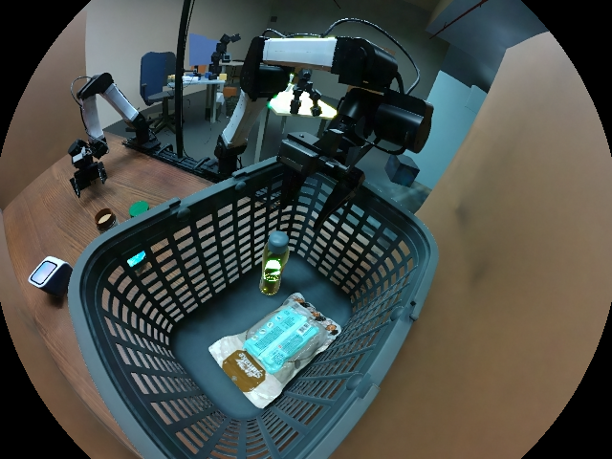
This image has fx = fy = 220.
distant one of the grey plastic basket located at column 108, row 364, the light teal packet located at column 276, row 345:
The light teal packet.
farther of the surface at column 422, row 241 and the surface at column 238, row 108:
The surface at column 238, row 108.
measured depth of the white electronic gadget located at column 67, row 268:
30.0 centimetres.
the yellow oil bottle located at column 271, row 284 depth from viewpoint:
40.3 centimetres.
depth at the surface at column 90, row 179:
47.0 centimetres.
the surface at column 485, row 263 observed depth:
18.3 centimetres.
the surface at column 381, row 278 depth (from camera):
37.7 centimetres.
